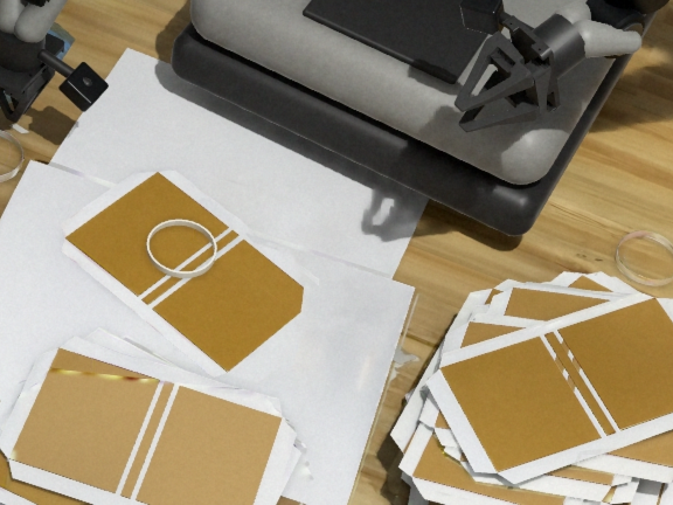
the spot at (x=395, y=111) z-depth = 2.15 m
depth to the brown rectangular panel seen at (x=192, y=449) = 1.96 m
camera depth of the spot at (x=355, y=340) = 2.11 m
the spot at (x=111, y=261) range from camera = 2.12 m
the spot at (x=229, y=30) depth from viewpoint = 2.19 m
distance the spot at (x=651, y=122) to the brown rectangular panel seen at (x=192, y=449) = 0.83 m
